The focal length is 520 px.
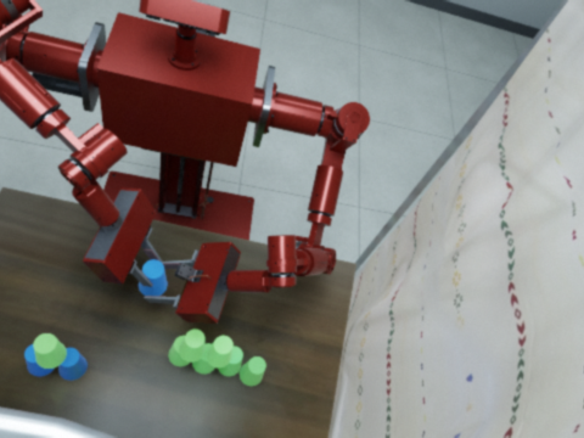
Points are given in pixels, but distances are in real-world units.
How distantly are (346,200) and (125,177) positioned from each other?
1058 mm

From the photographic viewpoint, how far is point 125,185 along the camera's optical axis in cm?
202.1

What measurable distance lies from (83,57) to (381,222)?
5.806 ft

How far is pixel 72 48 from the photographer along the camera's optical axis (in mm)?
1090

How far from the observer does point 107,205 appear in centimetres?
89.7

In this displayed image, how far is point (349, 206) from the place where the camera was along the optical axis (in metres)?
2.560

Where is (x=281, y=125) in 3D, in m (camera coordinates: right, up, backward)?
(-0.023, 0.212, -1.180)

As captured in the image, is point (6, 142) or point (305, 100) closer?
point (305, 100)

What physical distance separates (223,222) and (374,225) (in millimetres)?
838

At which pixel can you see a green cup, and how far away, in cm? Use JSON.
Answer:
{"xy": [248, 377], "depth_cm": 125.1}

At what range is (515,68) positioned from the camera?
98.4cm

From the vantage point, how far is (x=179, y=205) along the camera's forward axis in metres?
1.910

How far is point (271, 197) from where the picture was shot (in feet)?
8.121

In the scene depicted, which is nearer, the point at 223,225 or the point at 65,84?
the point at 65,84

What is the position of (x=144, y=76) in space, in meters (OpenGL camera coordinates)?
(-0.290, 0.282, -1.038)

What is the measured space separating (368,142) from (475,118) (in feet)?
5.590

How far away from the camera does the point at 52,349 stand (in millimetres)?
1072

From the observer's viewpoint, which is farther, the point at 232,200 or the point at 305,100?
the point at 232,200
